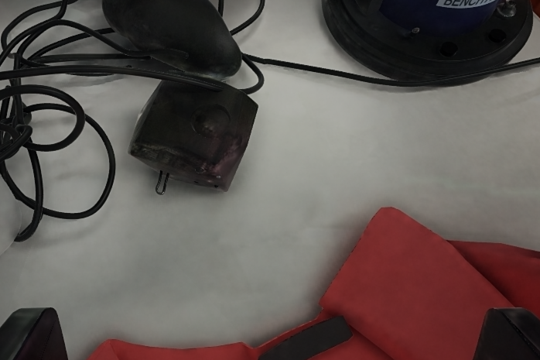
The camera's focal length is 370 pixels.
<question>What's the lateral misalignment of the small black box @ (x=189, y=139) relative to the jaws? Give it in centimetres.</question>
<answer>left: 3.3cm</answer>
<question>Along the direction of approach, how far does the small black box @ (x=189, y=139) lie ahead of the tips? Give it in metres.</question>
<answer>0.119m</answer>
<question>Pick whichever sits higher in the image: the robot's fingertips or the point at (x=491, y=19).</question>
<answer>the point at (x=491, y=19)</answer>
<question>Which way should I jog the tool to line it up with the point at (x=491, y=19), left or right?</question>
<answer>right</answer>
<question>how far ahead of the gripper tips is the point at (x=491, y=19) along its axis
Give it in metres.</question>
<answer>0.227m</answer>
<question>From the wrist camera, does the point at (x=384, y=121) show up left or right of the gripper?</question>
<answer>right</answer>
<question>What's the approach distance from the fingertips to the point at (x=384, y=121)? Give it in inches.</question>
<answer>7.3in</answer>
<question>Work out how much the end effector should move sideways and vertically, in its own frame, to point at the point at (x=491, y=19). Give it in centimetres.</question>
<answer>right: 18.0cm, then up: 6.9cm</answer>
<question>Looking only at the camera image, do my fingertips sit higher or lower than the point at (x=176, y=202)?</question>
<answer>lower</answer>
